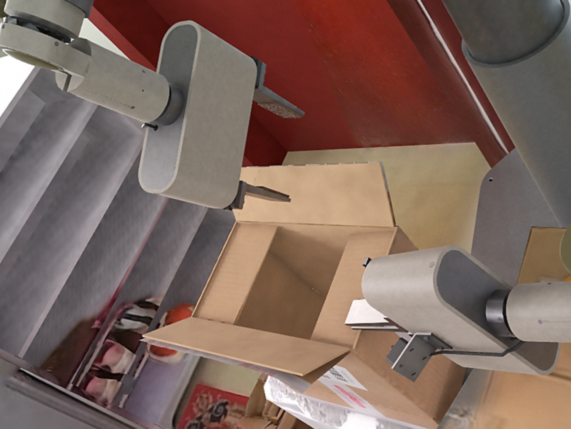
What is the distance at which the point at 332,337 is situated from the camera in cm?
67.0

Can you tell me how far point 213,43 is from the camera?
1.893 feet

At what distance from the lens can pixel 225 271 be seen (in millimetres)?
810

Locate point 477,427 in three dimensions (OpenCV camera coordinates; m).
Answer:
(0.206, 0.228, 0.711)

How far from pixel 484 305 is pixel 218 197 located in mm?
249

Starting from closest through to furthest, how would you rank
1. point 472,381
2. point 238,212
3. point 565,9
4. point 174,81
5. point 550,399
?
point 174,81 < point 550,399 < point 472,381 < point 238,212 < point 565,9

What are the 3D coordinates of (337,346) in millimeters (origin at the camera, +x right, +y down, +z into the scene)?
(50, 128, 639)

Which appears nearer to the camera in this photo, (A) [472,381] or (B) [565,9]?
(A) [472,381]

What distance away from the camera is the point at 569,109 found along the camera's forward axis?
98.4 centimetres

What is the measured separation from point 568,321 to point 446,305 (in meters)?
0.081

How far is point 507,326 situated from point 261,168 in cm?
37.1

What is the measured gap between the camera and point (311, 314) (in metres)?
0.956

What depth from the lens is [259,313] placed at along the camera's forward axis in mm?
880

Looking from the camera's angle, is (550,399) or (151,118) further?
(550,399)

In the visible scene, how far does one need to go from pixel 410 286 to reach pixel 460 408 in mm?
309

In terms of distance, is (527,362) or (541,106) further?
(541,106)

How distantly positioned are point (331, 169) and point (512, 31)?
1.212ft

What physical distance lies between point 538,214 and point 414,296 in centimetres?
105.5

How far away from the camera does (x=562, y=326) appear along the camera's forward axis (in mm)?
443

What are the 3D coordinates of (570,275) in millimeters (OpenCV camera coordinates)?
(321, 69, 745)

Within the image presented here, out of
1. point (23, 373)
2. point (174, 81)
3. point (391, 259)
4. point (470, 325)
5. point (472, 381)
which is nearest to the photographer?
point (470, 325)

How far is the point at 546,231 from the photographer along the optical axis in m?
0.793

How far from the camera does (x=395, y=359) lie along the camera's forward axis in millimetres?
553
